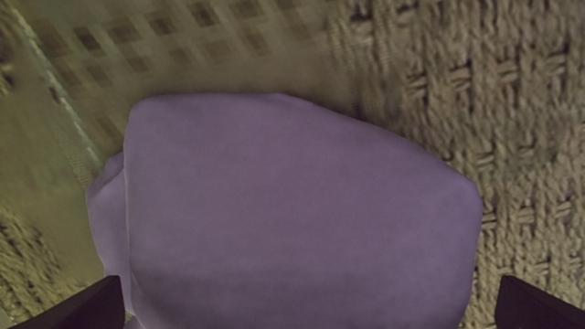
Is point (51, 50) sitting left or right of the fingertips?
left
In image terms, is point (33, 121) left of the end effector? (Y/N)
Y
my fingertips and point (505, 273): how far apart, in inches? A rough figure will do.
3
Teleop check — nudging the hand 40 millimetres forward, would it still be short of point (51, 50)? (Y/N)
N
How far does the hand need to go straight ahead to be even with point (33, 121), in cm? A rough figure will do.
2
